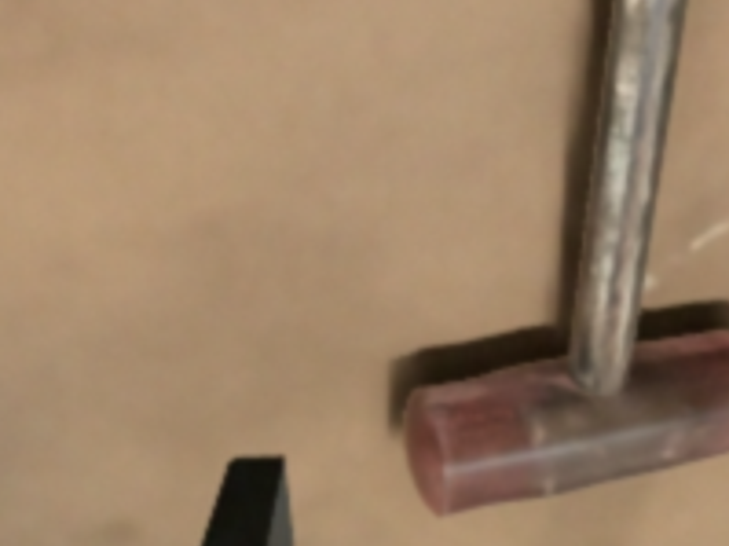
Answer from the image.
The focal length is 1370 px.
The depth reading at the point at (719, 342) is 13.5 inches.
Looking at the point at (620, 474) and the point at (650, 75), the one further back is the point at (620, 474).
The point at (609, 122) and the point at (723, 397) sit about 3.3 inches from each other.
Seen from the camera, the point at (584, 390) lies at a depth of 12.9 inches.
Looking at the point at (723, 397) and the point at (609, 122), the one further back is the point at (723, 397).
